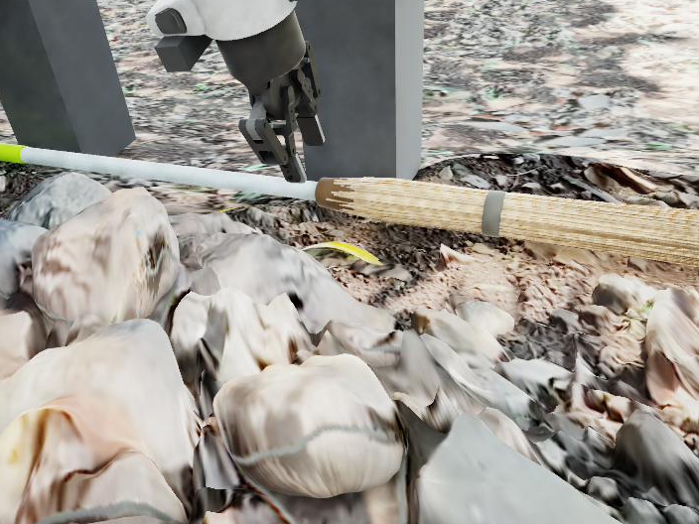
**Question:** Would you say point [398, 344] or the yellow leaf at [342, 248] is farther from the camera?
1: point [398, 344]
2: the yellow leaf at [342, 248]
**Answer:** 2

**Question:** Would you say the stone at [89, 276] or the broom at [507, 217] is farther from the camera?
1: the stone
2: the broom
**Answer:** 2

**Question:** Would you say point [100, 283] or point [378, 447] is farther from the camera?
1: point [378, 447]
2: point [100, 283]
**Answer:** 2

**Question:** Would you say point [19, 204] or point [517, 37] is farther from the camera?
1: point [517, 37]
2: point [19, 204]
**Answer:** 1

